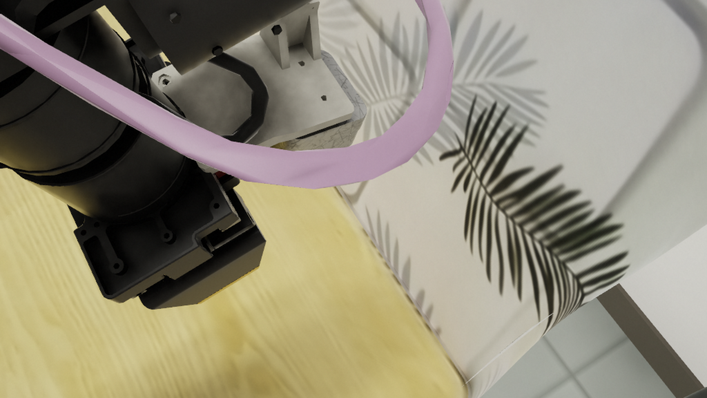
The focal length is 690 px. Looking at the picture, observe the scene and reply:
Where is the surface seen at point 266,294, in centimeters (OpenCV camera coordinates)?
(-8.1, 8.8, 63.7)

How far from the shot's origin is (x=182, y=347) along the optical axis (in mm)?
595

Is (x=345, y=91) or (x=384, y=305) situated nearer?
(x=345, y=91)

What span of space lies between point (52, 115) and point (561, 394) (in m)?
1.425

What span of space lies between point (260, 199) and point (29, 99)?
0.506 m

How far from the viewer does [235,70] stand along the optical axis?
243mm

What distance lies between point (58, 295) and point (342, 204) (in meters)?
0.280

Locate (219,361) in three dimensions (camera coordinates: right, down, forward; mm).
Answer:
(-116, 141, 595)

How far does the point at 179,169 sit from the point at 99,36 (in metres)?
0.075

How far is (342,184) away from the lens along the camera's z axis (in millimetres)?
102

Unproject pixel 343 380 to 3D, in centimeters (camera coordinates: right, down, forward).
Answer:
(-0.9, 16.1, 60.8)

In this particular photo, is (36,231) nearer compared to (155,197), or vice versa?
(155,197)

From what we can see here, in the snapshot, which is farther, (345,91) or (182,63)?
(345,91)

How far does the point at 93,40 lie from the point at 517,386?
4.518 feet

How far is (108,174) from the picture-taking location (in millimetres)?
234

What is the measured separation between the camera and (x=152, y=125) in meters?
0.096

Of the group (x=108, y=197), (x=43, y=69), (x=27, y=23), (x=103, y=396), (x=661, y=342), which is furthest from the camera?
(x=661, y=342)

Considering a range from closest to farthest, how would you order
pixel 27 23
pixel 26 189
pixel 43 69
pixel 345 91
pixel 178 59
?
pixel 43 69 → pixel 27 23 → pixel 178 59 → pixel 345 91 → pixel 26 189

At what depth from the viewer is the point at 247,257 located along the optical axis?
313mm

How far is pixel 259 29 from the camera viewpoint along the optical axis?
0.215m

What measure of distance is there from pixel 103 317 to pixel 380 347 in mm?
247

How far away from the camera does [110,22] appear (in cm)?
77.4

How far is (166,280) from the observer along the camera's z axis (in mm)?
303
